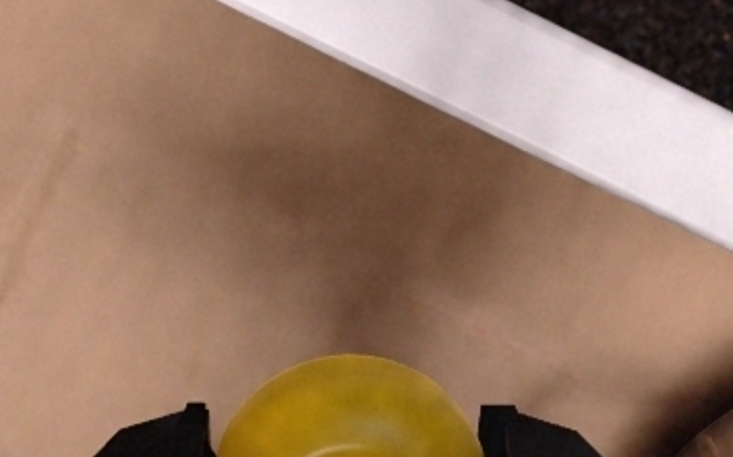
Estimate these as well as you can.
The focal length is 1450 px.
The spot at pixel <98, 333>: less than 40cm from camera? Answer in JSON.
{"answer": true}
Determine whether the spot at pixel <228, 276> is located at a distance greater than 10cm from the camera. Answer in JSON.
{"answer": true}
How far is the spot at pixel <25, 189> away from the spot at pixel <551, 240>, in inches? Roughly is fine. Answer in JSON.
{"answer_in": 3}
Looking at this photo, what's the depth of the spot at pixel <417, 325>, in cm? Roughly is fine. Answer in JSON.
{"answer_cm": 23}
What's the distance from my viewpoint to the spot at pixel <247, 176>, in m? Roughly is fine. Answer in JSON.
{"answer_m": 0.22}
